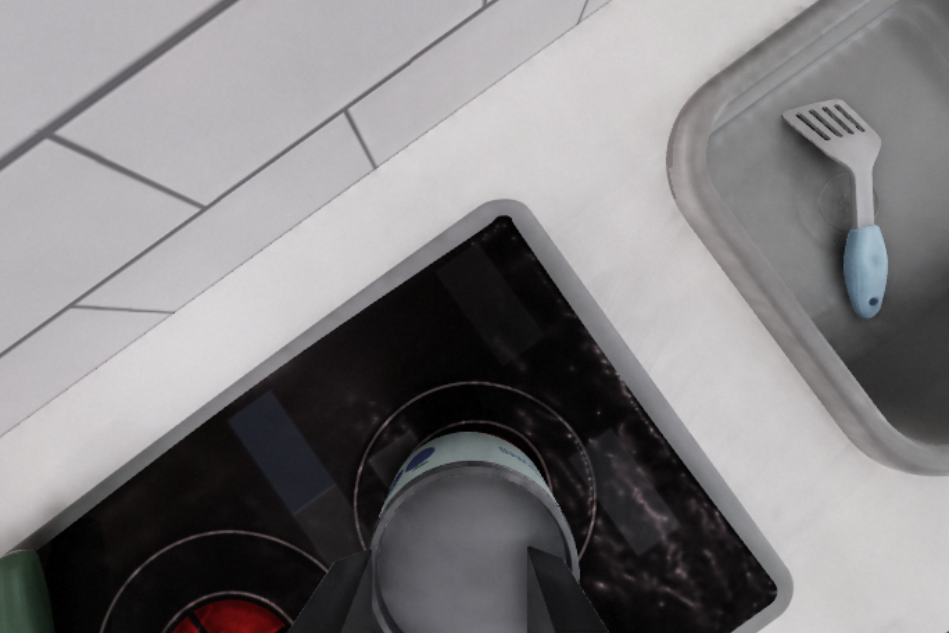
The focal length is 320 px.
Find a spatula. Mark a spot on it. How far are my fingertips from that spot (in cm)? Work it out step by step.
Where the fingertips would meet: at (449, 592), depth ~ 9.5 cm
Spatula: at (856, 260), depth ~ 17.6 cm
Forward = object depth - fingertip depth = 17.6 - 9.5 = 8.1 cm
Right of the fingertips ~ 22.0 cm
Down from the fingertips ~ -11.3 cm
Straight-line distance = sqrt(forward**2 + right**2 + down**2) = sqrt(8.1**2 + 22.0**2 + (-11.3)**2) = 26.0 cm
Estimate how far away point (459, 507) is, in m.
0.099
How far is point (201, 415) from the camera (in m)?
0.127
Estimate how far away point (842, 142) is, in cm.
17.3
